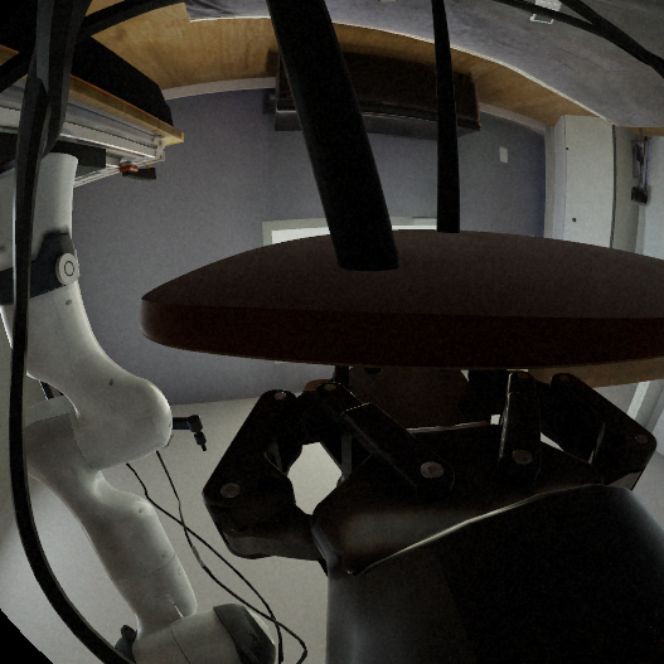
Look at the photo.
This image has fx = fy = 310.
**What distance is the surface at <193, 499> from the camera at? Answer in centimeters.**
The depth is 152.6 cm.

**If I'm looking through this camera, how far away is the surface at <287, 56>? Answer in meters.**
Roughly 0.105 m from the viewpoint.

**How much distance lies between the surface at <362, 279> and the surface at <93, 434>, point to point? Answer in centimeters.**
Close to 36.2 cm.

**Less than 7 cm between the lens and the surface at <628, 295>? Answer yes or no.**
No.

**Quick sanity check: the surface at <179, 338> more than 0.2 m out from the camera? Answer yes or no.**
No.

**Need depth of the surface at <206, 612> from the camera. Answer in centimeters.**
About 26.0 cm from the camera.

